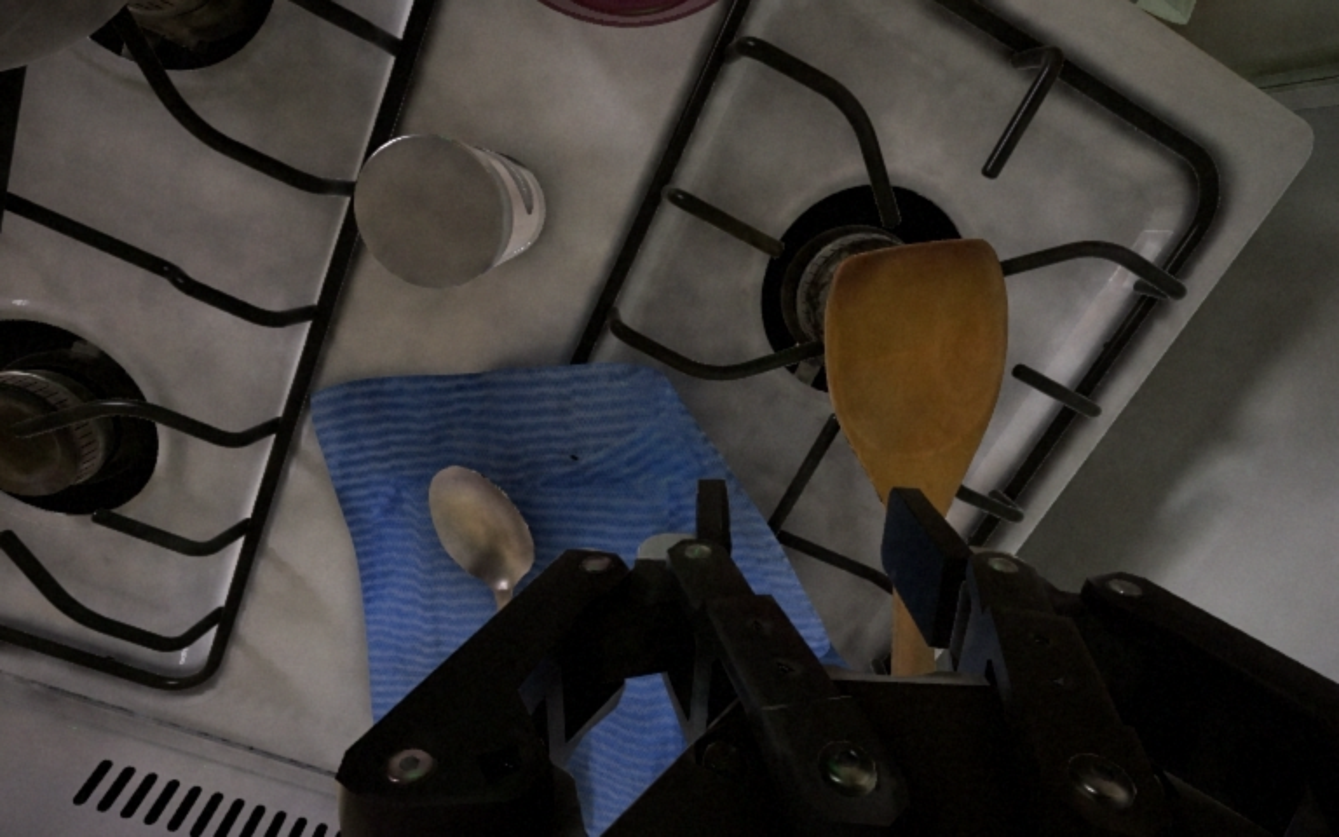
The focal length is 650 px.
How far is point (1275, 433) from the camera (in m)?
0.328
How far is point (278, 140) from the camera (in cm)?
28.3
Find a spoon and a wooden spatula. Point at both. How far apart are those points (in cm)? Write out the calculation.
Spoon: pixel (496, 527), depth ≈ 28.0 cm
Wooden spatula: pixel (942, 349), depth ≈ 26.1 cm
Gap across the image ≈ 19.9 cm
Depth gap = 28.0 - 26.1 = 1.9 cm
Total distance = sqrt(gap across the image^2 + depth gap^2) = sqrt(19.9^2 + 1.9^2) = 20.0 cm
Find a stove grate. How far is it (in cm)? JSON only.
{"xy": [1205, 166], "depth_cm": 27.7}
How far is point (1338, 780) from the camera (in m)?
0.078
